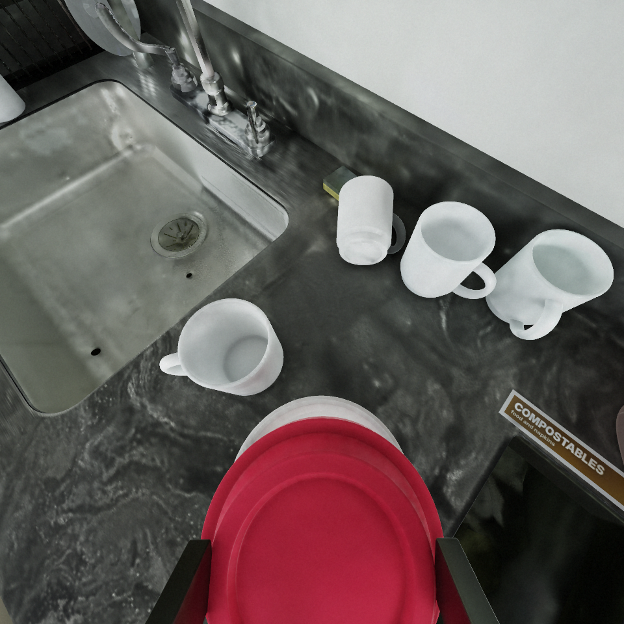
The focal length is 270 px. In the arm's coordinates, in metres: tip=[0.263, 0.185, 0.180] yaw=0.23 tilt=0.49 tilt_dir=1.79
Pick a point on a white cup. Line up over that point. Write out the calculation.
White cup: at (359, 211)
Spot straight below the gripper: (325, 467)
Error right in the image ≈ 0.039 m
Error up in the image ≈ 0.267 m
Image right, in the arm's axes = (cos(yaw), sin(yaw)) = (cos(0.23), sin(0.23)) = (0.974, 0.228)
Image up, in the arm's axes = (-sin(yaw), cos(yaw)) = (-0.228, 0.974)
Move = error right * image right + error up * image up = 0.039 * (0.974, 0.228) + 0.267 * (-0.228, 0.974) = (-0.023, 0.269) m
Goal = tip + move = (0.263, 0.185) + (-0.023, 0.269) = (0.240, 0.454) m
Distance to move = sqrt((-0.023)^2 + 0.269^2) = 0.270 m
Lined up before the move (within 0.02 m)? 0.270 >= 0.02, so no
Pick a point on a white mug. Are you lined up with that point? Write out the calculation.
White mug: at (244, 361)
Spot straight below the gripper: (325, 467)
Error right in the image ≈ -0.091 m
Error up in the image ≈ 0.106 m
Image right, in the arm's axes = (cos(yaw), sin(yaw)) = (cos(0.23), sin(0.23)) = (0.974, 0.228)
Image up, in the arm's axes = (-sin(yaw), cos(yaw)) = (-0.228, 0.974)
Move = error right * image right + error up * image up = -0.091 * (0.974, 0.228) + 0.106 * (-0.228, 0.974) = (-0.113, 0.082) m
Goal = tip + move = (0.263, 0.185) + (-0.113, 0.082) = (0.150, 0.267) m
Distance to move = sqrt((-0.113)^2 + 0.082^2) = 0.140 m
Lined up (within 0.02 m)? 0.140 >= 0.02, so no
